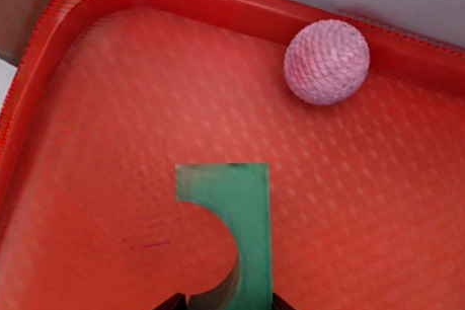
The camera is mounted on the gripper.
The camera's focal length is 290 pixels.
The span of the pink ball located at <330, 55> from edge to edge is 1.6 inches.
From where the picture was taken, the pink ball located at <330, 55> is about 5.0 inches away.
